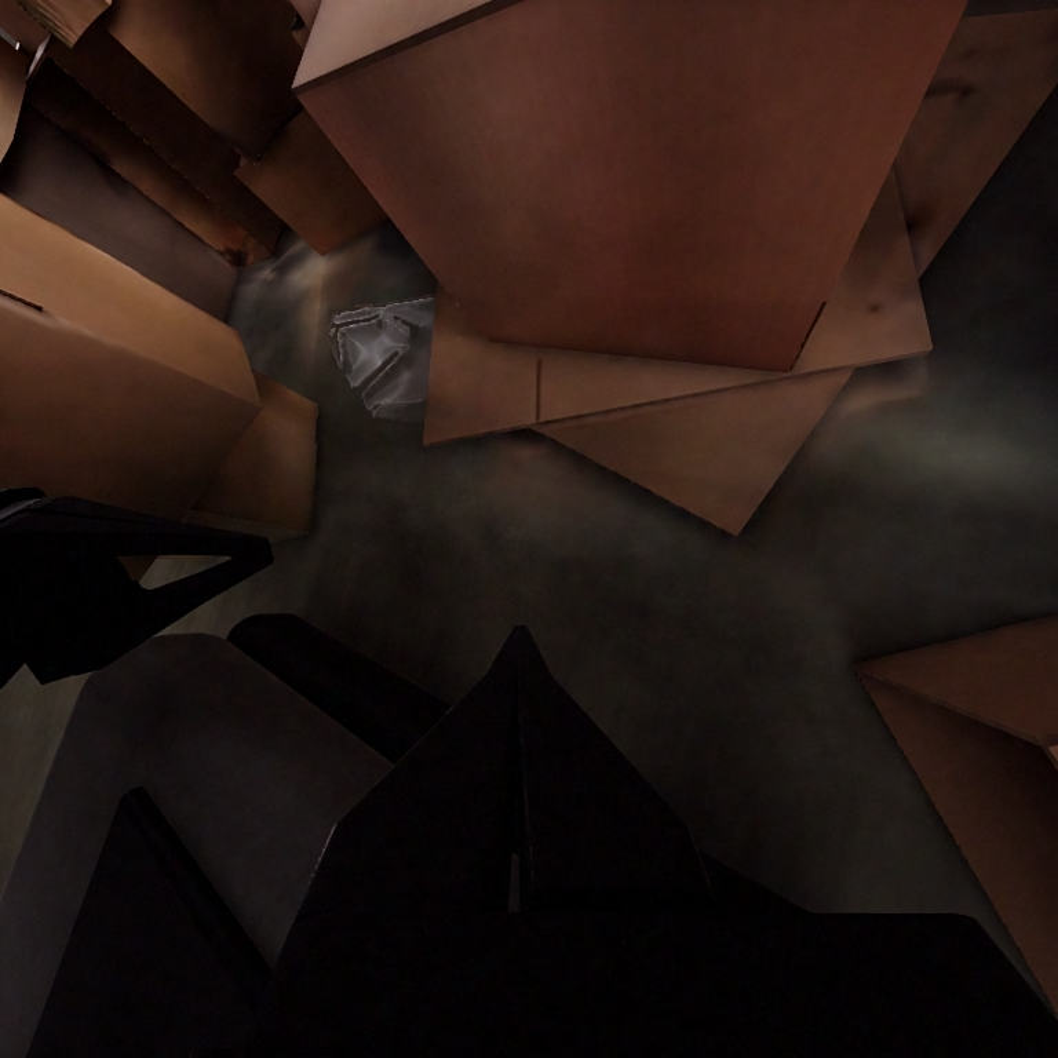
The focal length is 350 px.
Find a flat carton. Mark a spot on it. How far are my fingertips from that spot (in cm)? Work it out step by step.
Where the fingertips would meet: at (519, 644), depth ~ 11.6 cm
Flat carton: at (693, 442), depth ~ 25.5 cm
Ahead = object depth - fingertip depth = 25.5 - 11.6 = 13.9 cm
Right of the fingertips ~ 12.2 cm
Down from the fingertips ~ -9.9 cm
Straight-line distance = sqrt(ahead**2 + right**2 + down**2) = sqrt(13.9**2 + 12.2**2 + (-9.9)**2) = 21.0 cm
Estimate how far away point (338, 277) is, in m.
0.544
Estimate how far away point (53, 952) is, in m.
0.185
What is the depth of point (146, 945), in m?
0.147
